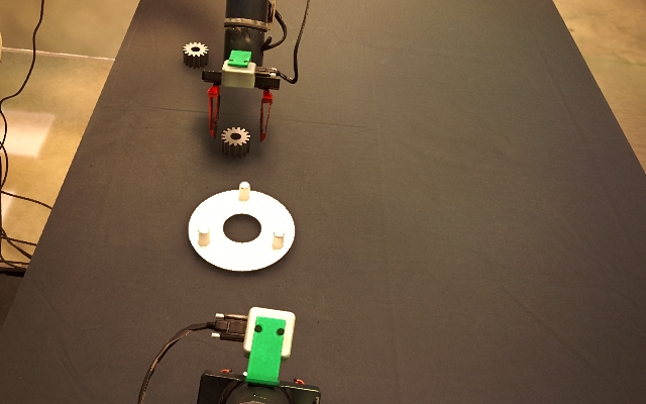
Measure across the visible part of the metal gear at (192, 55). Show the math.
Actual size ~ 4.3 cm
Endpoints: (182, 55), (208, 55)
Size in pixels = 208 - 182 = 26 px
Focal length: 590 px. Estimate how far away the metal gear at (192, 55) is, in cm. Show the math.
Depth = focal length * actual size / size in pixels = 590 * 4.3 / 26 = 97.6 cm
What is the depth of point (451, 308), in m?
0.736
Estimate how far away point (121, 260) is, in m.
0.723
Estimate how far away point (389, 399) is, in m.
0.644
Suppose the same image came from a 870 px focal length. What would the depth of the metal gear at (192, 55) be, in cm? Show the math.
Depth = focal length * actual size / size in pixels = 870 * 4.3 / 26 = 143.9 cm
